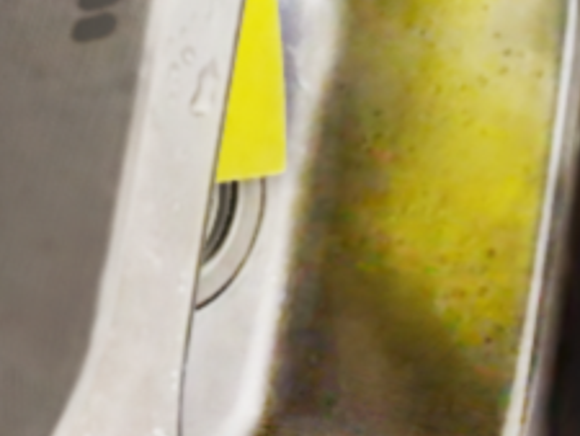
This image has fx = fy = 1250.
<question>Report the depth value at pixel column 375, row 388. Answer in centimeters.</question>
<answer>That's 54.1 centimeters.</answer>
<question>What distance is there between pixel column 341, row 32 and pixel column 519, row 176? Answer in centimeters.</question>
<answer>They're about 12.9 centimeters apart.</answer>
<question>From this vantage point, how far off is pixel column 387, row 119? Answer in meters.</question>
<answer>Pixel column 387, row 119 sits about 0.571 meters away.</answer>
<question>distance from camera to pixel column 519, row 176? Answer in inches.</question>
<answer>20.3 inches.</answer>
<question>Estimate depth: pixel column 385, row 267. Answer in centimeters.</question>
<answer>Estimated at 55.2 centimeters.</answer>
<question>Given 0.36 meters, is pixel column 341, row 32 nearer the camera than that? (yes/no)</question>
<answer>No.</answer>
